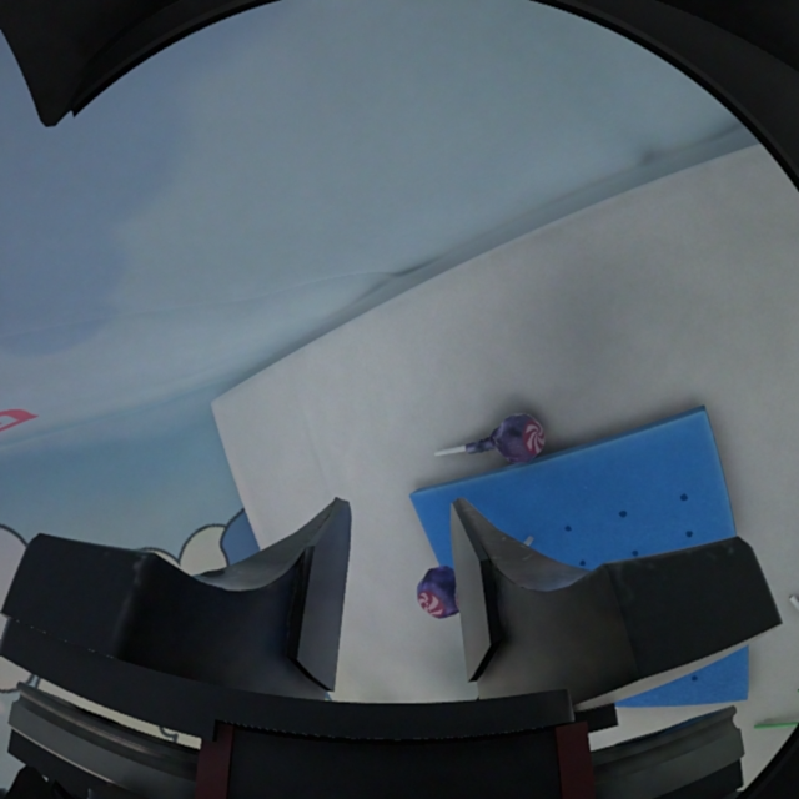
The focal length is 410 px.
**which way to nudge the arm for the purple lollipop @ column 509, row 437, left or right**
right

**what's the side-to-side gap from the fingers to pixel column 264, row 477**
left by 15.4 cm

**Pixel column 549, row 250 sits on which side of the fingers, left or right?**
right

**What distance along the pointing axis separates the jaws from the purple lollipop @ column 509, row 437?**
approx. 5.5 cm

**Would you say pixel column 789, row 330 is less than 27 cm from the gripper's fingertips? Return a boolean.**
true

**How far should I advance the hand so its fingertips are level with pixel column 264, row 477?**
approx. 19.1 cm

